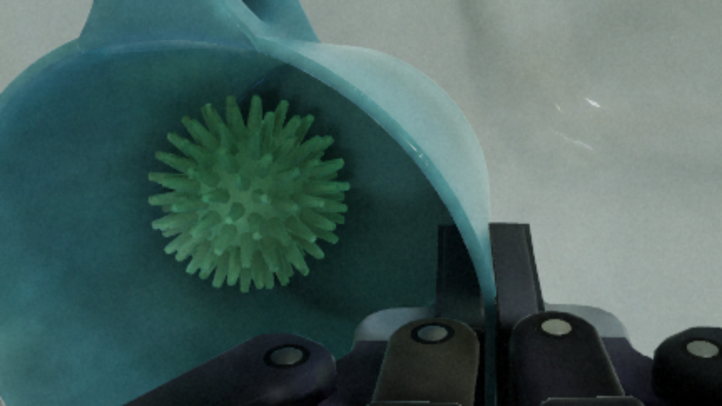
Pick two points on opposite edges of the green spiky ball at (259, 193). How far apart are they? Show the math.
Physical size ≈ 3.8 cm
Edges: (157, 193), (343, 193)
Size in the image = 343 - 157 = 186 px
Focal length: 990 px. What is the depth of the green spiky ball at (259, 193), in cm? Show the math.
Distance from the camera = focal length * physical size / size in the image = 990 * 3.8 / 186 = 20.2 cm
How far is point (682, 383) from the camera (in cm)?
12.2
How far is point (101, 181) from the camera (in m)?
0.193
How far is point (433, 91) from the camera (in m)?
0.196
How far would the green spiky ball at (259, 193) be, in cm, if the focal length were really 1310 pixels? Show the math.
Distance from the camera = focal length * physical size / size in the image = 1310 * 3.8 / 186 = 26.8 cm
